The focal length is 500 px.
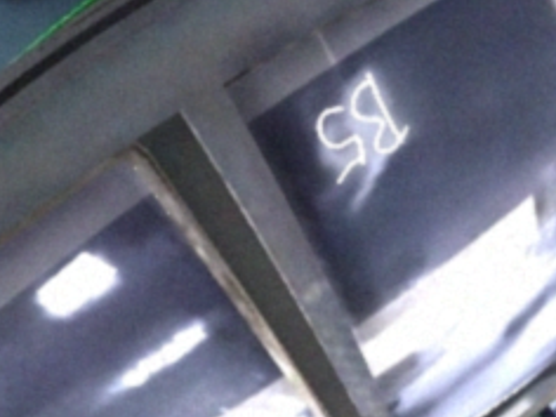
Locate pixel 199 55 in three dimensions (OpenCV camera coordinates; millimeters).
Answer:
(-17, -35, 109)

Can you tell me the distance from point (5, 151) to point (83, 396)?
96 millimetres

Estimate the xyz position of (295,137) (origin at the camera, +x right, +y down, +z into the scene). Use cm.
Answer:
(0.5, -2.0, 14.1)

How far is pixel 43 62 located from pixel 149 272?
6.8 centimetres

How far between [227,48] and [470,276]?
5.67 inches

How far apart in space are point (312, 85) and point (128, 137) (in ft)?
0.174

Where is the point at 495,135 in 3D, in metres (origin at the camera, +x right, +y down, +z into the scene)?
(0.079, -0.028, 0.171)

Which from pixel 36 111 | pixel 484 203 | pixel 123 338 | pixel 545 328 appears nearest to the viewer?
pixel 36 111

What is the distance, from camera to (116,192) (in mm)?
128

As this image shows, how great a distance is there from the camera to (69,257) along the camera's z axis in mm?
131

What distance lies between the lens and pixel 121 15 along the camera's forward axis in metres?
0.125

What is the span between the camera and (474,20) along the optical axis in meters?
0.146

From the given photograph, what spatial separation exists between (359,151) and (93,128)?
8.0 cm

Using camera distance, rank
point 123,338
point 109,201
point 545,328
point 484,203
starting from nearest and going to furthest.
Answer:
1. point 109,201
2. point 123,338
3. point 484,203
4. point 545,328

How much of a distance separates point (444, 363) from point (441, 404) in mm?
35

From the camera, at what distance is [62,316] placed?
0.452ft

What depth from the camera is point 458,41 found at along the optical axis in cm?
14.7

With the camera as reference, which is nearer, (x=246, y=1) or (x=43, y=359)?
(x=246, y=1)

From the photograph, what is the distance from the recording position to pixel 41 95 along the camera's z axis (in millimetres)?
99

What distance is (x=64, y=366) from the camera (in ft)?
0.479

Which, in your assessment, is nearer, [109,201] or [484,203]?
[109,201]

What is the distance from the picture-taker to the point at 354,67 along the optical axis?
13.8cm

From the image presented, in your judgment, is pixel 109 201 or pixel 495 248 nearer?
pixel 109 201
